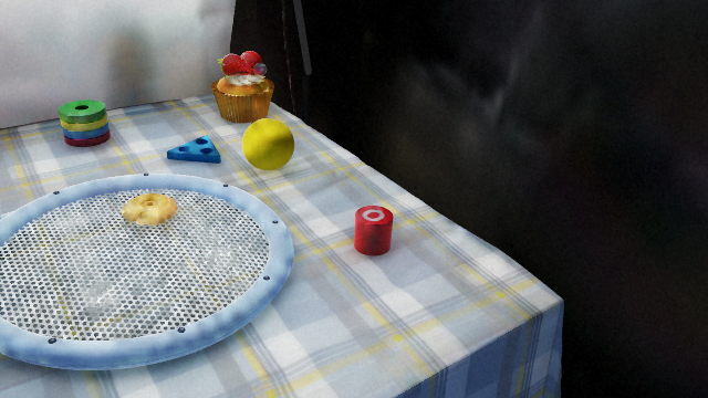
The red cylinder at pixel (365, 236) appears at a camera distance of 0.47 m.
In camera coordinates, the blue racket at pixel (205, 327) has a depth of 0.38 m.
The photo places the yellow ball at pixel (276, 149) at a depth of 0.57 m.
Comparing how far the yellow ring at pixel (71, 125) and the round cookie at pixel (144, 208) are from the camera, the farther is the yellow ring.
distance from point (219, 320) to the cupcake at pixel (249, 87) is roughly 0.35 m
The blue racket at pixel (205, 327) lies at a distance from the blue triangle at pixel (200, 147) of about 0.28 m.
